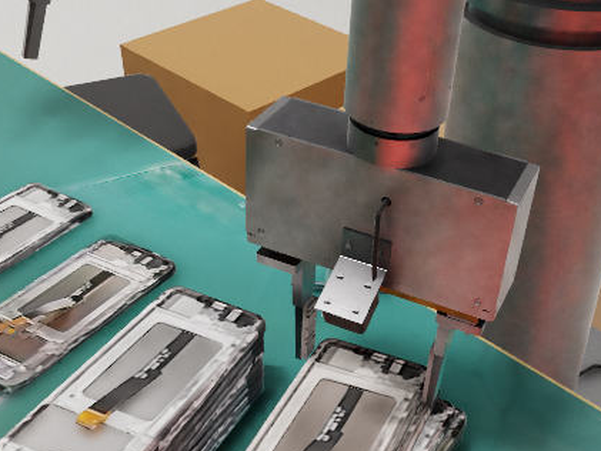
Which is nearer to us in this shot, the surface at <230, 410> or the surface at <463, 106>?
The surface at <230, 410>.
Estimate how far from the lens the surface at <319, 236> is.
About 0.481 meters.
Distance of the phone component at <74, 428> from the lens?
About 0.500 meters.
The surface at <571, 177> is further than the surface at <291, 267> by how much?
About 0.180 meters.
